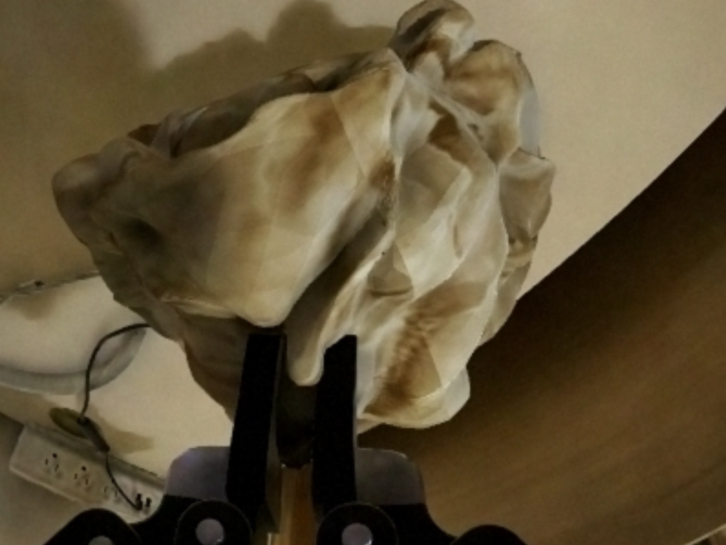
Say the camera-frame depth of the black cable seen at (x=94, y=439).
378 mm
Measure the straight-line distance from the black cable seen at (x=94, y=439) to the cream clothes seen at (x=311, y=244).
420 mm
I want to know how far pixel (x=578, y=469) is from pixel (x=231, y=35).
350 mm
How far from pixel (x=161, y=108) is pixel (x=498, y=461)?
356 mm
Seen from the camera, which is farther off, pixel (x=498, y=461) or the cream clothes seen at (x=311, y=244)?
pixel (x=498, y=461)
